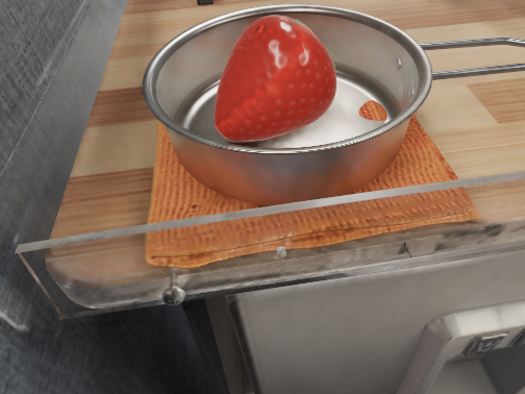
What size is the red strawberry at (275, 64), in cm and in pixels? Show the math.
Physical size ≈ 4.0 cm
Edge pixels: (275, 14), (275, 137)
Size in pixels = 137 − 14 = 123 px
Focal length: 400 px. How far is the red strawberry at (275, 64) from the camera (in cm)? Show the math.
Depth = focal length × physical size ÷ size in pixels = 400 × 4.0 ÷ 123 = 13.0 cm
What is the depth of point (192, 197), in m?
0.13
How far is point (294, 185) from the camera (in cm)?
11.9
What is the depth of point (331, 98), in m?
0.14
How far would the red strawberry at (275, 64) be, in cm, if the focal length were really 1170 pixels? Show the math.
Depth = focal length × physical size ÷ size in pixels = 1170 × 4.0 ÷ 123 = 38.0 cm
